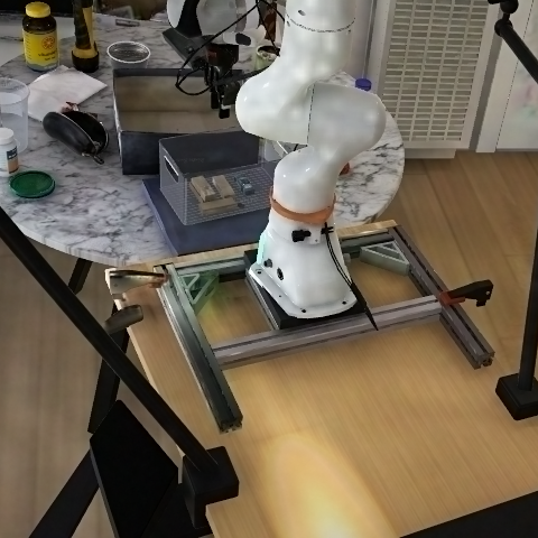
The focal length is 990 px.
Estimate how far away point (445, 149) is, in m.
3.851
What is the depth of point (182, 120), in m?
2.424
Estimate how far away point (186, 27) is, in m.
1.819
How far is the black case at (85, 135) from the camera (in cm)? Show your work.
Actual span ≈ 14.8 cm
Opposite edges: (49, 112), (106, 148)
Span in the image = √((106 - 49)² + (148 - 112)²) = 67 px
Distance = focal length × actual span / span in the image = 990 × 14.8 / 67 = 218.7 cm
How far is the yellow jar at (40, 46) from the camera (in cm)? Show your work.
Actual span ≈ 13.9 cm
Opposite edges: (39, 17), (42, 72)
Span in the image = √((42 - 39)² + (72 - 17)²) = 55 px
Distance = focal length × actual span / span in the image = 990 × 13.9 / 55 = 250.2 cm
